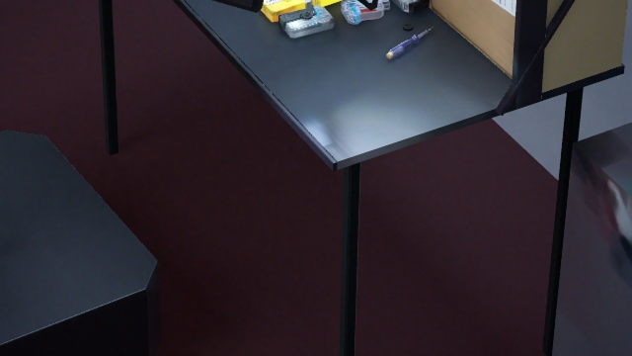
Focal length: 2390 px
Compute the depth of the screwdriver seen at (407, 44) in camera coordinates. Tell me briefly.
4.40 m or so.
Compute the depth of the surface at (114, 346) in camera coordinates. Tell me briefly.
4.66 m or so.
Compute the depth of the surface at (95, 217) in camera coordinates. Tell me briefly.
4.80 m or so.
